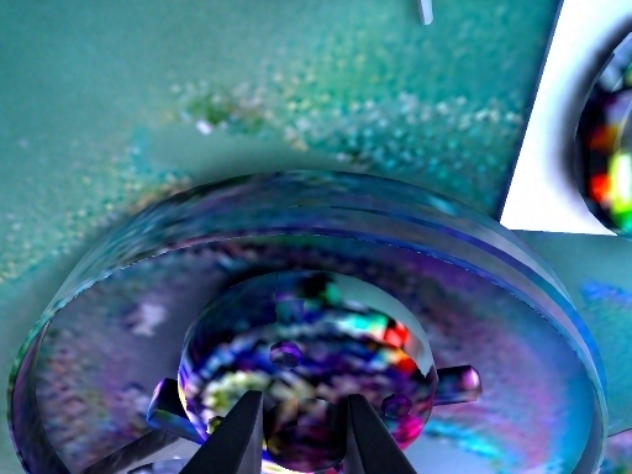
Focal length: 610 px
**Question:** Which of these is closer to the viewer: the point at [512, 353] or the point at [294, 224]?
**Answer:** the point at [294, 224]

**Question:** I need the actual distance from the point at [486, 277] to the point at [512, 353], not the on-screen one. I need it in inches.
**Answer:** 1 inch

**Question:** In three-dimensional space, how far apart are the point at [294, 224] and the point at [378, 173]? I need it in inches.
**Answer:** 1 inch

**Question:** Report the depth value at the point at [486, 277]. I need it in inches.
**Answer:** 4 inches

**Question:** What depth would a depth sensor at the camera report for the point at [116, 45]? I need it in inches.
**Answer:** 4 inches

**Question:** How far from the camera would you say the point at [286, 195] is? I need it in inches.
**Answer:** 4 inches

